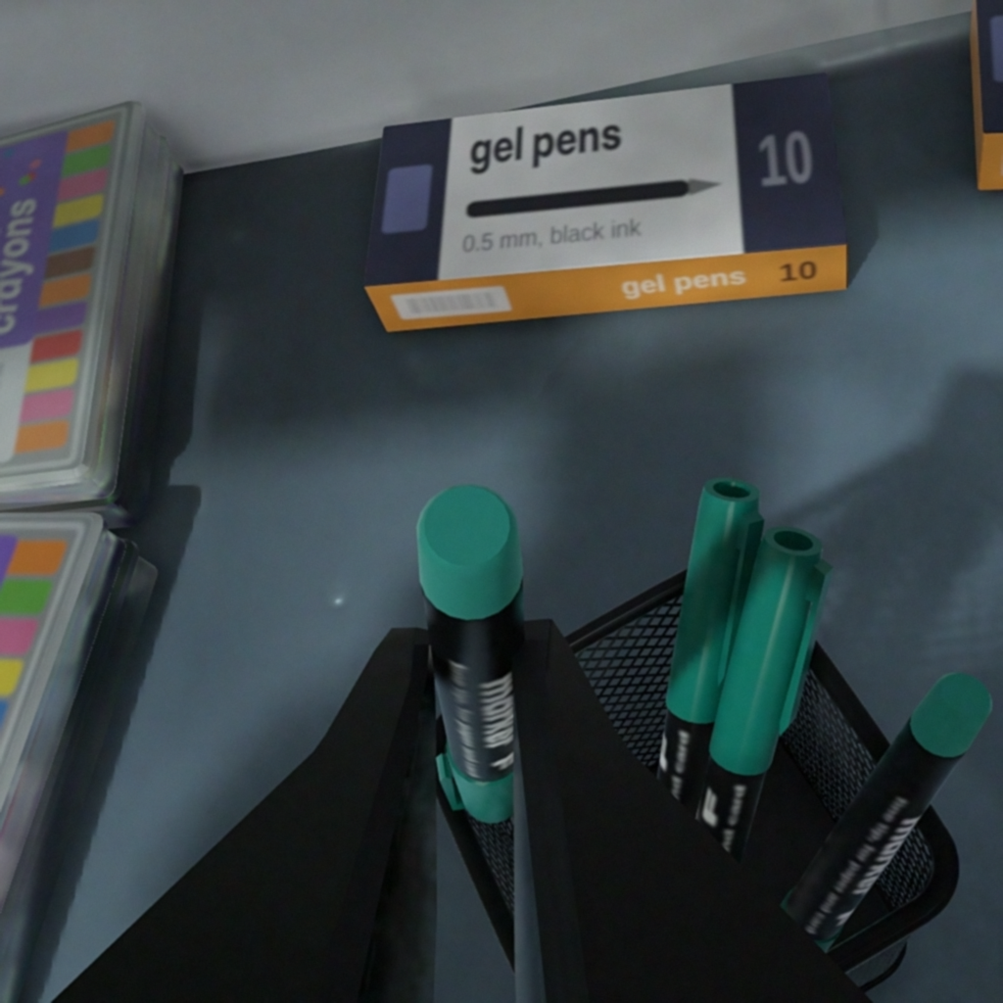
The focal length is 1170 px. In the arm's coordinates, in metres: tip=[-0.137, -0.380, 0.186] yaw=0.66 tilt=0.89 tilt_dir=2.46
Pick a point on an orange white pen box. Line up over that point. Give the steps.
Orange white pen box: pixel (736, 161)
Spot straight below the gripper: (674, 934)
Offset right in the image ≈ 0.036 m
Offset up in the image ≈ 0.243 m
Image right, in the arm's axes = (cos(yaw), sin(yaw)) = (cos(0.66), sin(0.66)) = (0.790, 0.613)
Image up, in the arm's axes = (-sin(yaw), cos(yaw)) = (-0.613, 0.790)
Move = offset right · image right + offset up · image up = 0.036 · (0.790, 0.613) + 0.243 · (-0.613, 0.790) = (-0.121, 0.214) m
New position = tip + move = (-0.137, -0.380) + (-0.121, 0.214) = (-0.258, -0.166) m
Length of the move = √((-0.121)² + 0.214²) = 0.246 m
Already lined up (within 0.02 m)? 0.246 ≥ 0.02, so no
